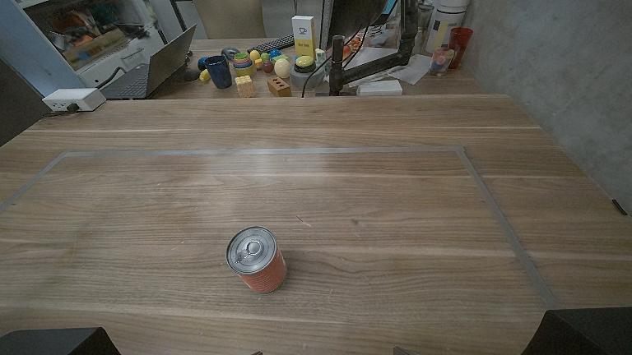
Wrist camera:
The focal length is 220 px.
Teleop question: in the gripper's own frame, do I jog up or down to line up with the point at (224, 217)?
For pointing at the point at (224, 217), the required vertical shift in the gripper's frame is down.

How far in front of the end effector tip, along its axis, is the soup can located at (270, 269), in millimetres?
157 mm from the fingertips.

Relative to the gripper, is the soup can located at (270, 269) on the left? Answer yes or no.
yes

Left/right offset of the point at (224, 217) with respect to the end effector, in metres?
Roughly 0.194 m left for the point at (224, 217).

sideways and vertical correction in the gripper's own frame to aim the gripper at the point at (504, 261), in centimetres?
To line the gripper up with the point at (504, 261) in its own frame, it should move 30.1 cm right and 8.8 cm down.

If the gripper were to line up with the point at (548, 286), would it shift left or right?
Pretty sure it's right.

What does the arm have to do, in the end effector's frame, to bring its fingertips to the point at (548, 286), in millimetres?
In the tool frame, the offset from the fingertips to the point at (548, 286) is 346 mm right, 109 mm down and 199 mm forward.

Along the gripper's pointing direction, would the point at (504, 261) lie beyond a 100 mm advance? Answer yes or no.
yes

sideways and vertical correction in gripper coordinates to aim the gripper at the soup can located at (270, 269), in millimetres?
It's 69 mm left and 54 mm down in the gripper's frame.

